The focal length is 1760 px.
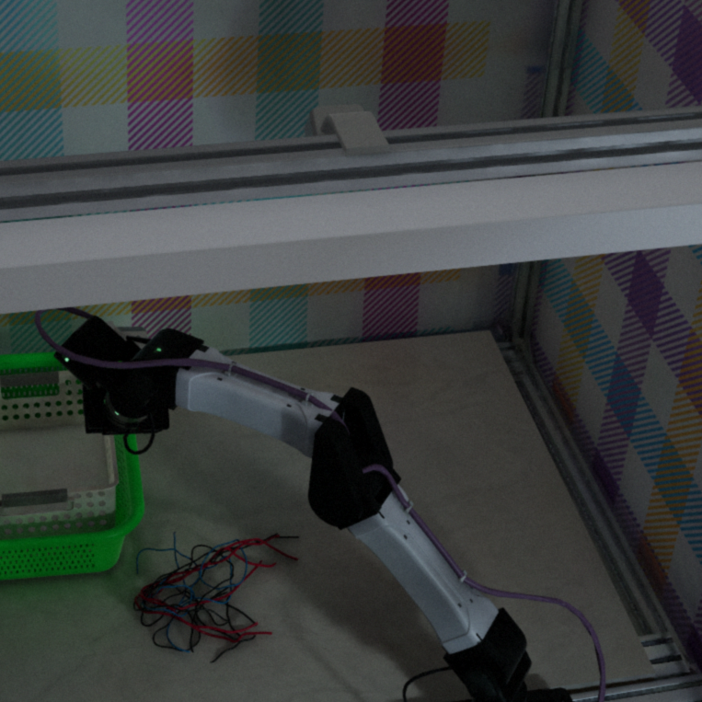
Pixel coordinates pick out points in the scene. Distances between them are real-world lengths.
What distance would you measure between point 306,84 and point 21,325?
0.540 m

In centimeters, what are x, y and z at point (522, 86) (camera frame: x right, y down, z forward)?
(24.2, -37.4, 249.6)

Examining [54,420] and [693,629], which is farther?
[54,420]

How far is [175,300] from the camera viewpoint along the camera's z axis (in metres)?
2.569

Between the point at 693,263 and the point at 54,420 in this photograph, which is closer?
the point at 693,263

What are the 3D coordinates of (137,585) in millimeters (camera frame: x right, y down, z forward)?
(-271, 298, 2244)

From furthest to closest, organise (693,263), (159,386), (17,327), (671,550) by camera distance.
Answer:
(17,327) → (671,550) → (693,263) → (159,386)

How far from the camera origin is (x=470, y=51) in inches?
95.94

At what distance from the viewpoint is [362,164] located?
1226mm

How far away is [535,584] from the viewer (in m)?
2.291

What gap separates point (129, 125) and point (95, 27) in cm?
15.7

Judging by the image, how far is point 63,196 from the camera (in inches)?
46.89

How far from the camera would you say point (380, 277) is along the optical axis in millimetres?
2640

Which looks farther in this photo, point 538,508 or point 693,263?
point 538,508

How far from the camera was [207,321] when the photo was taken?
2.607 meters

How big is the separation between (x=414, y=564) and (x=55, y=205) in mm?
887

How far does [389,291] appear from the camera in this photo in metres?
2.660

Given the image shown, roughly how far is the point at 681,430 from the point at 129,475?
708 millimetres

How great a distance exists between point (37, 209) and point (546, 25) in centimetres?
139.5

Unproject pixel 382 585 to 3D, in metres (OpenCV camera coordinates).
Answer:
(0.040, 0.302, 2.272)

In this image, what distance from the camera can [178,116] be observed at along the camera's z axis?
2.382 metres

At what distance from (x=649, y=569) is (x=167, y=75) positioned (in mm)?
928

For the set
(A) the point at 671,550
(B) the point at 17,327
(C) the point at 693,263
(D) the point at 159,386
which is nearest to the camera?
(D) the point at 159,386
